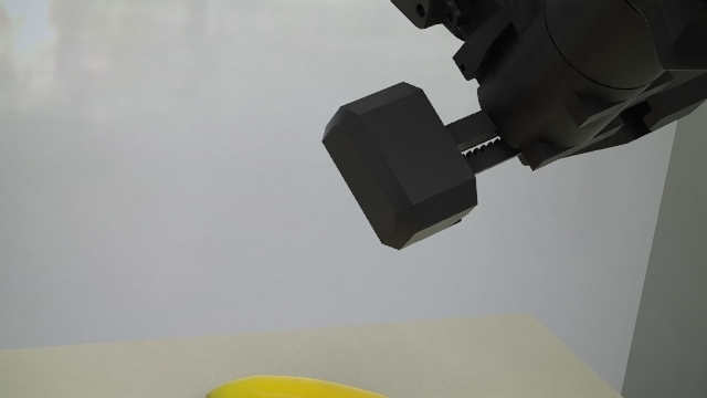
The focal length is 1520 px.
The surface at [637, 330] and the surface at [603, 85] differ in depth, and the closer of them is the surface at [603, 85].
The image puts the surface at [586, 54] at a depth of 58.4 centimetres.
Looking through the camera, the surface at [293, 391] is about 98.4 centimetres away.
Measured from the camera, the surface at [28, 362] is 104.3 centimetres away.
Out of the surface at [394, 217] and the surface at [221, 339], the one further from the camera is the surface at [221, 339].
From the surface at [637, 330] to the surface at [28, 362] it is 74.7 centimetres.
